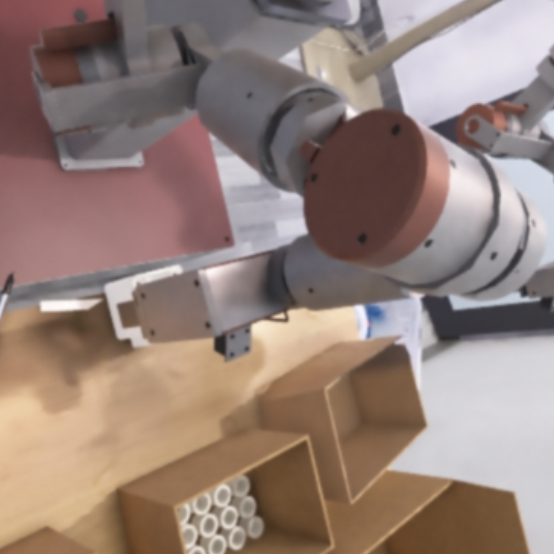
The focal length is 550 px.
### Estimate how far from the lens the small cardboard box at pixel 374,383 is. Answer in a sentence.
It's 72.1 centimeters away.

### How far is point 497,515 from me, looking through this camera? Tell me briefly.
61.8 centimeters or so.

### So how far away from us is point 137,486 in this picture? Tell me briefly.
Depth: 51.4 centimeters.

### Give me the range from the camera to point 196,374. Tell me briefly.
59.9 centimeters.

